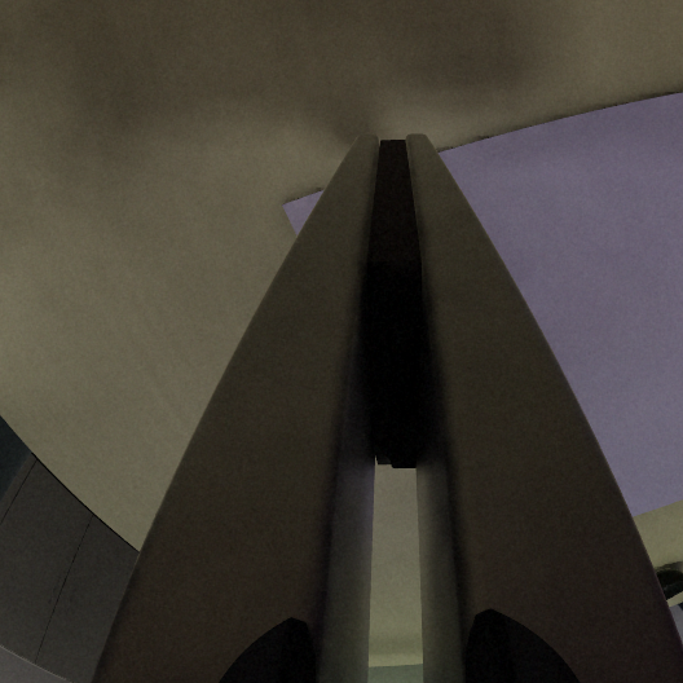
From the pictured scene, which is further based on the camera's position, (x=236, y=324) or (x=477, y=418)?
(x=236, y=324)

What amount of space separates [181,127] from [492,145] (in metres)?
0.107

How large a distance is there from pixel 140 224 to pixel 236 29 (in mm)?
84

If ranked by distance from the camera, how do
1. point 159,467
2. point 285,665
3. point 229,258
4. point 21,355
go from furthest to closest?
point 159,467
point 21,355
point 229,258
point 285,665

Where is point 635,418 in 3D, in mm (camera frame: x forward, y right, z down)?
(204, 155, 46)

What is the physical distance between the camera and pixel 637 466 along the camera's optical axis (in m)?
0.230

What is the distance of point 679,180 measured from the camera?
0.128 m

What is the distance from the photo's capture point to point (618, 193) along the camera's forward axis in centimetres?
13.5

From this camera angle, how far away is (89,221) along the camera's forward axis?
6.52 inches

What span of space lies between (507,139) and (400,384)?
11.9cm

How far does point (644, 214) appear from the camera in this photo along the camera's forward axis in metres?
0.138

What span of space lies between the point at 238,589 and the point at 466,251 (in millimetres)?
31

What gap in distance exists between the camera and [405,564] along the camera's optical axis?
318 millimetres

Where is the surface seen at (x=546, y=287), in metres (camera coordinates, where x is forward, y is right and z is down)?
(0.162, 0.079, -0.020)

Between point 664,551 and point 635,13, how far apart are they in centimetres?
43.5

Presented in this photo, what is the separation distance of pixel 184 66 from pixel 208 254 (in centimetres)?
7.2

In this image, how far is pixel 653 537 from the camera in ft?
0.980

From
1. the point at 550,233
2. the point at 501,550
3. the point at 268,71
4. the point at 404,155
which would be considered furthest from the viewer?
the point at 550,233

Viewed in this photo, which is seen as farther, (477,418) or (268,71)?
(268,71)

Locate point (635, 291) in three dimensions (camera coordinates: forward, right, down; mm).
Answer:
(159, 121, -18)

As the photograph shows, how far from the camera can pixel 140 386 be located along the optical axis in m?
0.221

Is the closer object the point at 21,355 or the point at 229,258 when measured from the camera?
the point at 229,258

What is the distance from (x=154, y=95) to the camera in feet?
0.436
